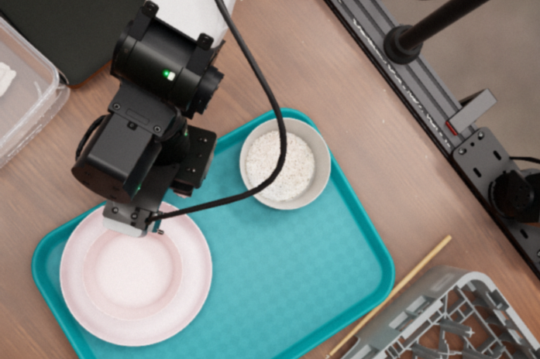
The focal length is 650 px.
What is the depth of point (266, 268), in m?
0.863
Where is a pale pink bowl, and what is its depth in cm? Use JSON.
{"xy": [146, 264], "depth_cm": 82.6}
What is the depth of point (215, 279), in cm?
84.8
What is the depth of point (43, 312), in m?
0.806
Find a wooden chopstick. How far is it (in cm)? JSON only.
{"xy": [405, 281], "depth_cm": 89.8}
